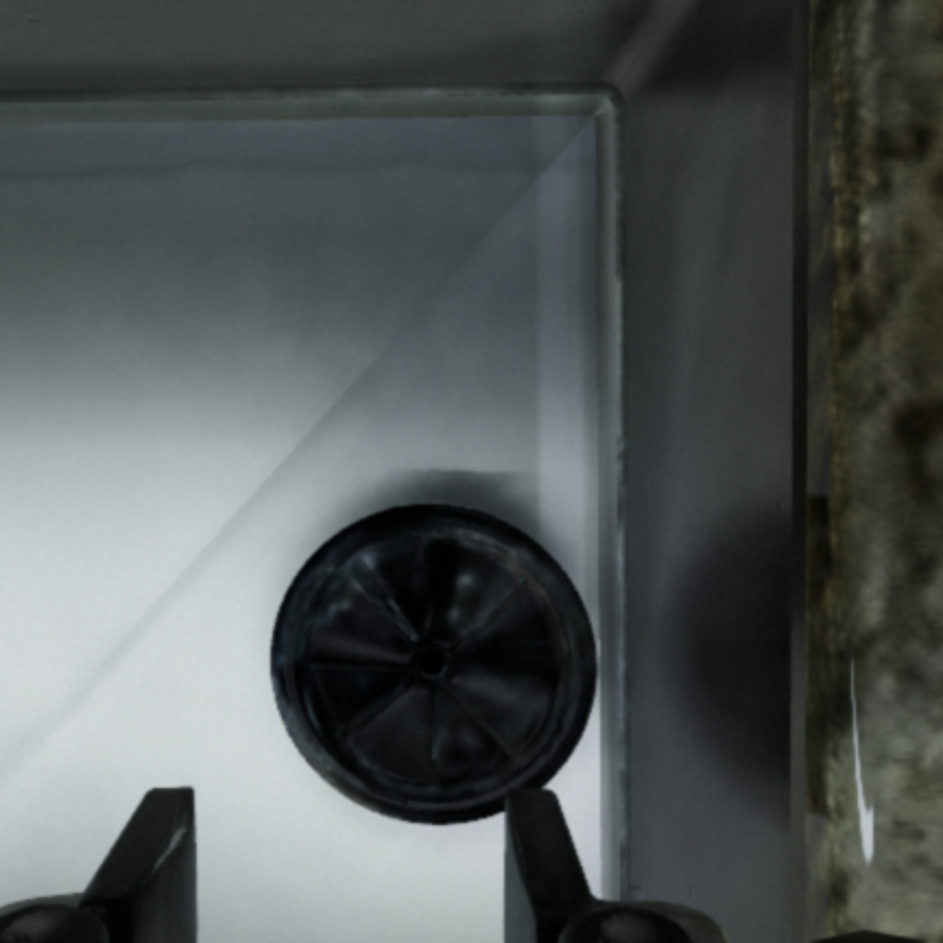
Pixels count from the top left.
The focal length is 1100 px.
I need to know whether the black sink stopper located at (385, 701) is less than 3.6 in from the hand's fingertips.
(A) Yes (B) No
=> (B) No
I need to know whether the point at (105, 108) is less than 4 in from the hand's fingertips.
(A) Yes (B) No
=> (B) No
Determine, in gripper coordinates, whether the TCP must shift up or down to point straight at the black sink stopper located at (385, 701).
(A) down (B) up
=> (A) down
